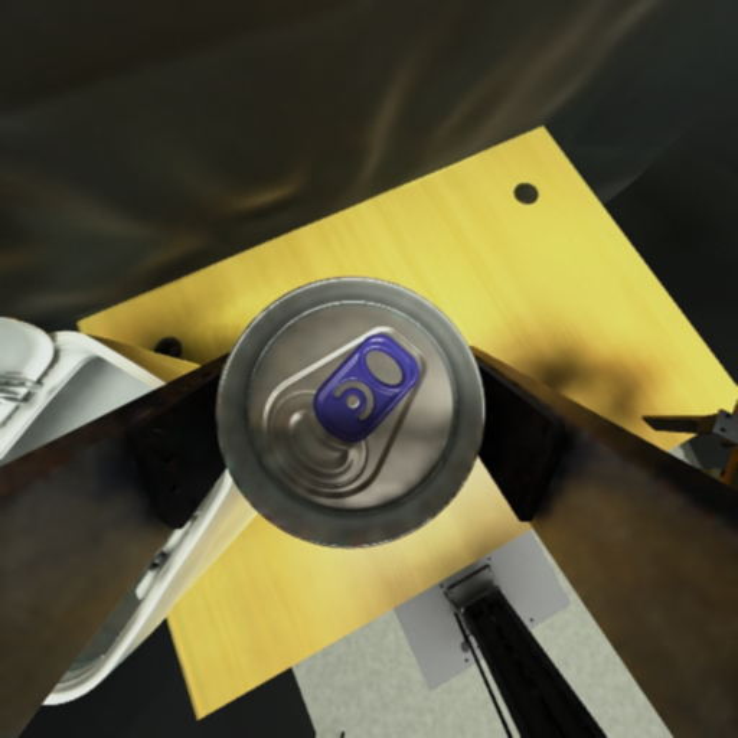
The estimated width of the pop can is 5.5 centimeters.
From the viewpoint of this photo, the pop can is 5.1 centimeters away.
